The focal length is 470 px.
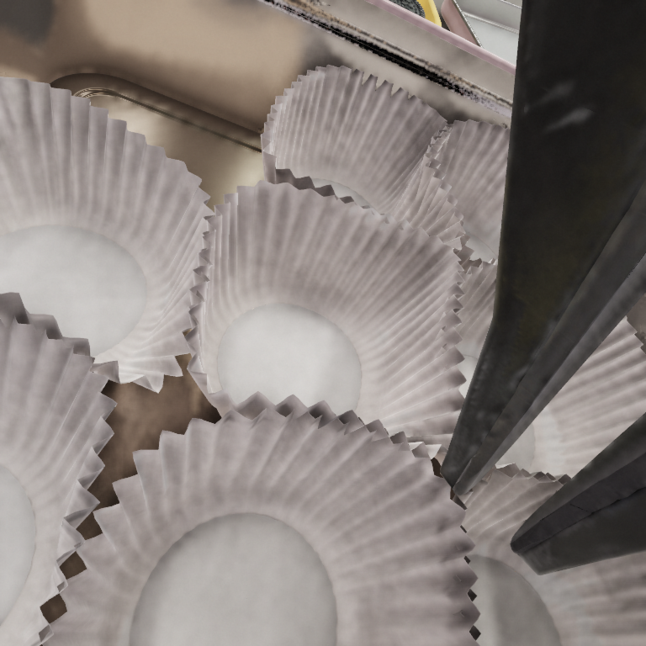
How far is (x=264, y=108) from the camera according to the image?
16.4 centimetres

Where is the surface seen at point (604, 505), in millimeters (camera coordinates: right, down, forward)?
(32, 21, 54)

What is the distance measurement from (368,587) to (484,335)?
8.4 centimetres

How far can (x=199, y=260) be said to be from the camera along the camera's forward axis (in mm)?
91

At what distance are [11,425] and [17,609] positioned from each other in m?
0.032

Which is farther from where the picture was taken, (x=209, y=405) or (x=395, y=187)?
(x=395, y=187)

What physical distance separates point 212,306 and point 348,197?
43 mm

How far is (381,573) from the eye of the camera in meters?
0.092

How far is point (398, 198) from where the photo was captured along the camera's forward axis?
0.545 ft

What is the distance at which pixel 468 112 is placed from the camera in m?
0.156

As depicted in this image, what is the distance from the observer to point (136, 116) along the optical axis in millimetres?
154

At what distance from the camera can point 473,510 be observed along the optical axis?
0.099 m

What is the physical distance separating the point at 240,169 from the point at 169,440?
0.356ft

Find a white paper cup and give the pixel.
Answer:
(329, 363)

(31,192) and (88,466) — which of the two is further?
(31,192)

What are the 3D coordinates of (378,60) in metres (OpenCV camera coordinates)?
(0.017, -0.082, 0.146)

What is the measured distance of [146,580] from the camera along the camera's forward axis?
0.292ft

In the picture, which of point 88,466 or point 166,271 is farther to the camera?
point 166,271
